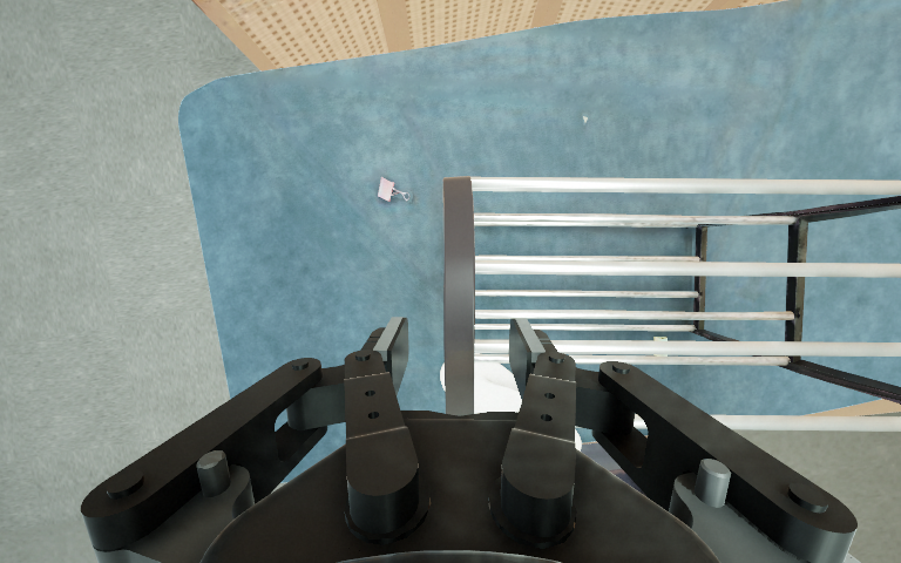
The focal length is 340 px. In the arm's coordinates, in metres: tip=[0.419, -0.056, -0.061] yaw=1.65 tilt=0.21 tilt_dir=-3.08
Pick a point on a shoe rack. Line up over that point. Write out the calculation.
Shoe rack: pixel (780, 353)
Where the gripper would land: (458, 331)
Gap right in the image ≈ 0.228 m
Gap up in the image ≈ -0.028 m
Image right, in the arm's axes = (cos(yaw), sin(yaw)) = (cos(1.65), sin(1.65)) = (-0.079, 0.997)
Image up, in the arm's axes = (-sin(yaw), cos(yaw)) = (-0.997, -0.079)
Move = gap right × image right + gap up × image up = 0.228 × (-0.079, 0.997) + (-0.028) × (-0.997, -0.079) = (0.010, 0.230) m
Goal = tip + move = (0.419, -0.056) + (0.010, 0.230) = (0.429, 0.174) m
Distance to move = √(0.010² + 0.230²) = 0.230 m
Lined up before the move (within 0.02 m)? 0.230 ≥ 0.02, so no
